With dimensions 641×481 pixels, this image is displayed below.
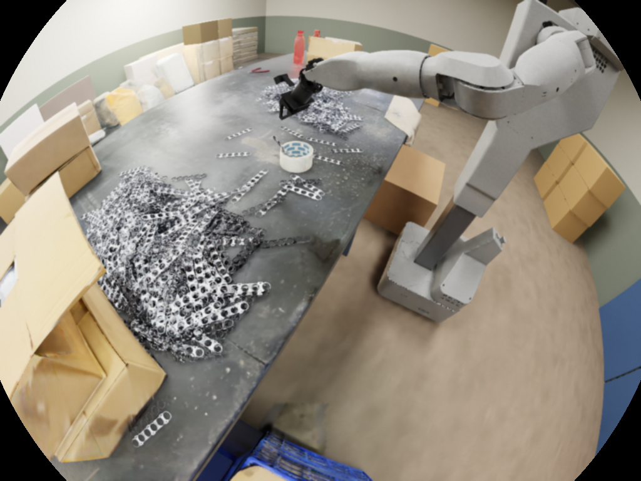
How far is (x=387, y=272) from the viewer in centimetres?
127.7

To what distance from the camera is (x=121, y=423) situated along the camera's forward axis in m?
0.211

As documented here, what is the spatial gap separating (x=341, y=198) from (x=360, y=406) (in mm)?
1094

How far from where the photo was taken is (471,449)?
855mm

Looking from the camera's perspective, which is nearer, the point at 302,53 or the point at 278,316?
the point at 278,316

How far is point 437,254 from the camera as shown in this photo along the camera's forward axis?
47.26 inches

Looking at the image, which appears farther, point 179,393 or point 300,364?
point 300,364

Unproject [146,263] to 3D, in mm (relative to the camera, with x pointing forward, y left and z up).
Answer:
(414, 367, -48)

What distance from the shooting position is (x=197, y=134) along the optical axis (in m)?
0.757

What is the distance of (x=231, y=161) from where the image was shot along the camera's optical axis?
2.188 feet

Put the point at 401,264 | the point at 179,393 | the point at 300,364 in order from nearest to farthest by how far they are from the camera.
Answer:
1. the point at 179,393
2. the point at 300,364
3. the point at 401,264

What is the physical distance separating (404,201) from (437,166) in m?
0.514

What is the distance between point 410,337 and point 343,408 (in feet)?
1.905

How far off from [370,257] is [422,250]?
44.6 cm

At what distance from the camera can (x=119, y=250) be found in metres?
0.418

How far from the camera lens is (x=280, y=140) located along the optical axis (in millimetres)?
755

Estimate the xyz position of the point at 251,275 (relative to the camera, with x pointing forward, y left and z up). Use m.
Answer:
(0.459, 0.137, -0.070)
